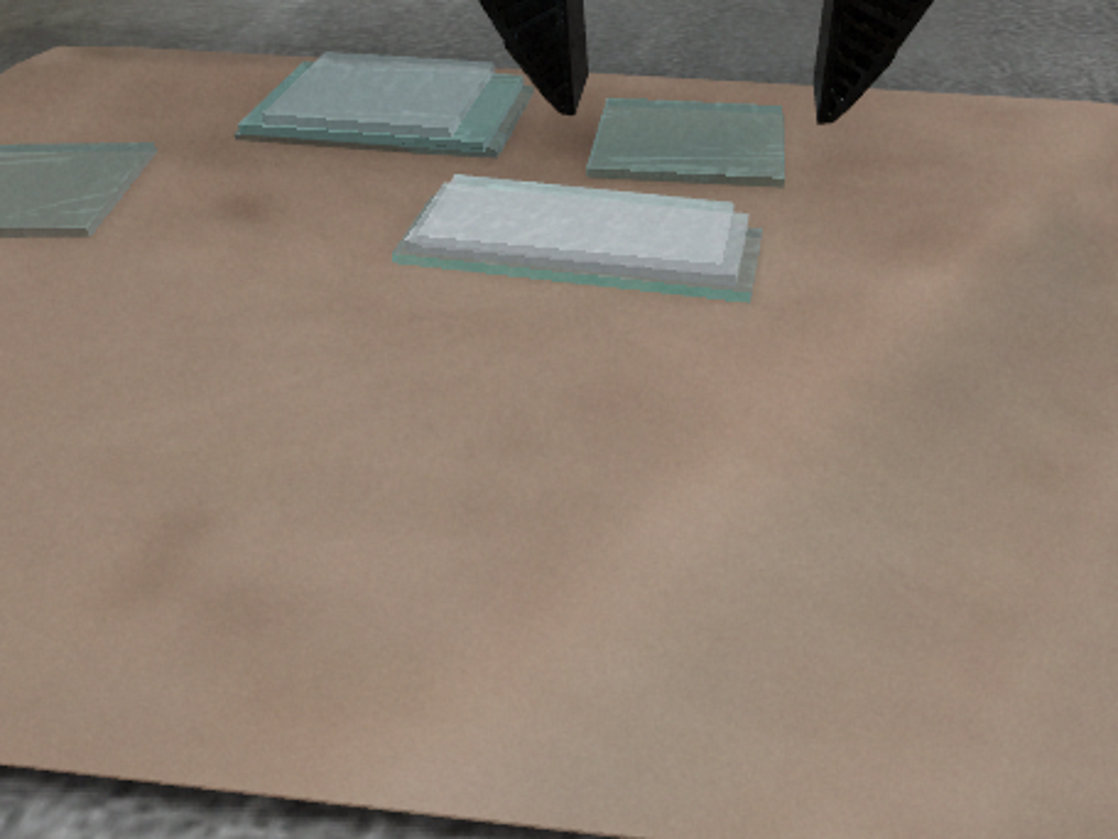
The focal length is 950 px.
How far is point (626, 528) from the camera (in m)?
0.17
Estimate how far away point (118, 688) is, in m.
0.14
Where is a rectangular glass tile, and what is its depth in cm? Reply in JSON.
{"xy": [457, 263], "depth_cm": 22.4}
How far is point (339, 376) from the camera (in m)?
0.20
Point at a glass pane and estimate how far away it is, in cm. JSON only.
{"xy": [699, 131], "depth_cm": 27.4}
